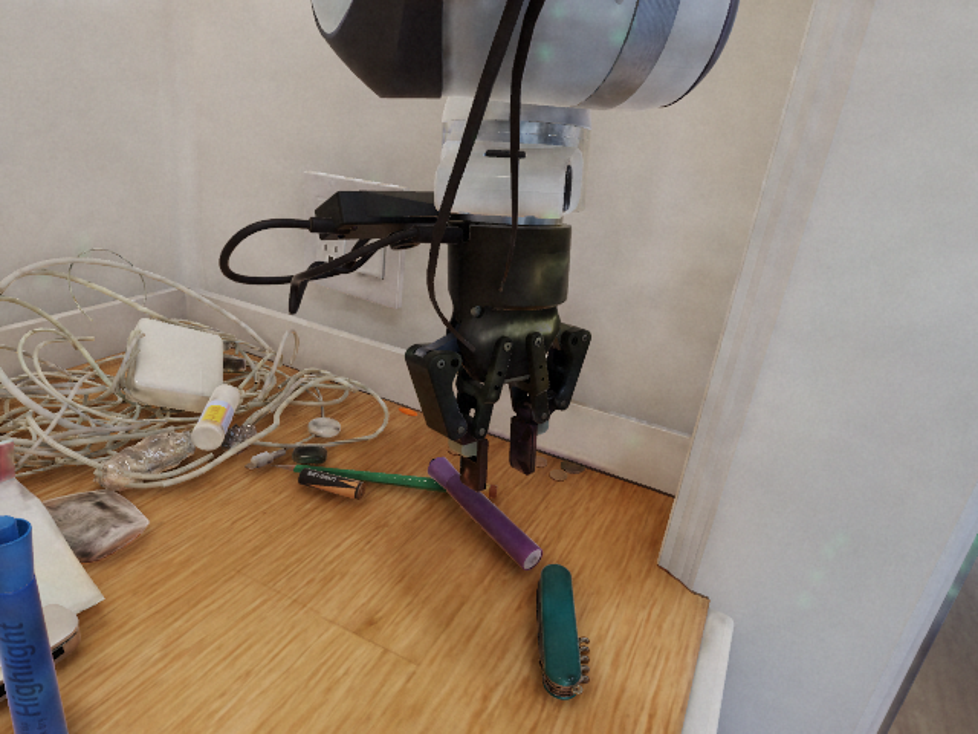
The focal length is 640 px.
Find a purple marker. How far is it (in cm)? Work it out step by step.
Location: (503, 526)
Edge pixels: (450, 477), (537, 564)
Size in pixels = sqrt((537 - 450)^2 + (564 - 477)^2) = 123 px
Physical size ≈ 9.2 cm
Distance = focal length * physical size / size in pixels = 640 * 9.2 / 123 = 47.9 cm
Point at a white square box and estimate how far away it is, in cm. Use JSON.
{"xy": [165, 379], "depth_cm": 53.1}
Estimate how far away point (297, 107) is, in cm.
59.7
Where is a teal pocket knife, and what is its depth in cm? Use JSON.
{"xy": [557, 578], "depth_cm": 40.6}
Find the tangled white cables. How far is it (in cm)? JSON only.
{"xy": [26, 392], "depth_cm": 51.2}
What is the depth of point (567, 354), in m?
0.444
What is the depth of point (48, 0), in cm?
52.7
